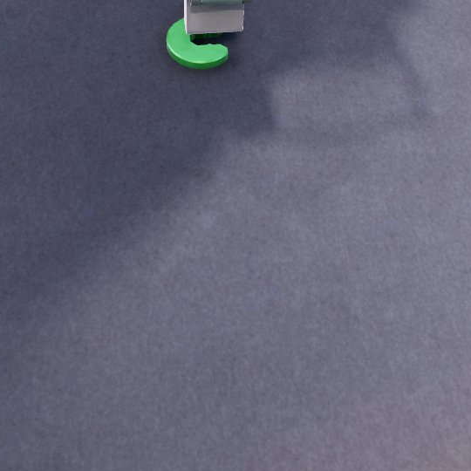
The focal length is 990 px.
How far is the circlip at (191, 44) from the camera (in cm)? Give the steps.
True size: about 2.3 cm
Edges: (166, 35), (227, 57)
Size in pixels = sqrt((227 - 166)^2 + (57 - 35)^2) = 65 px
Depth = focal length * true size / size in pixels = 990 * 2.3 / 65 = 35.0 cm
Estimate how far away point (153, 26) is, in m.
0.365
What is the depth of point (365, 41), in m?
0.375
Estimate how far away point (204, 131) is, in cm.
33.9
